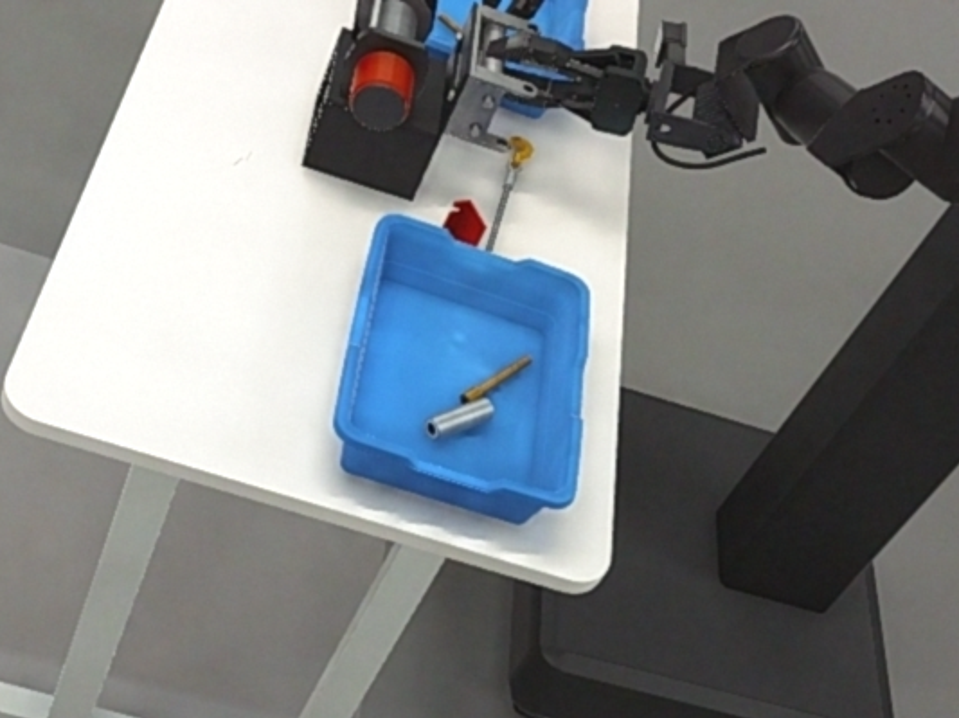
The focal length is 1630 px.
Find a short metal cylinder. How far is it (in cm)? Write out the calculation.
Location: (465, 418)
Endpoints: (424, 431), (492, 406)
Apparent span = sqrt((492 - 424)^2 + (431 - 406)^2) = 72 px
True span: about 7.5 cm
Distance from the camera = focal length * true span / apparent span = 1630 * 7.5 / 72 = 169.8 cm
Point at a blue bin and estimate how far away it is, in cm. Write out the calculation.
Location: (432, 321)
Endpoints: (347, 341), (581, 400)
Apparent span = sqrt((581 - 347)^2 + (400 - 341)^2) = 241 px
True span: about 24.1 cm
Distance from the camera = focal length * true span / apparent span = 1630 * 24.1 / 241 = 163.0 cm
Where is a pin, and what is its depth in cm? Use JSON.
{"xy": [483, 389], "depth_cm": 165.9}
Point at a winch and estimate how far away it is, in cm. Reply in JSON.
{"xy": [385, 78], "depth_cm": 165.9}
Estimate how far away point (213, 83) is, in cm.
183.4
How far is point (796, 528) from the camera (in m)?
2.274
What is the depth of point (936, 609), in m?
2.817
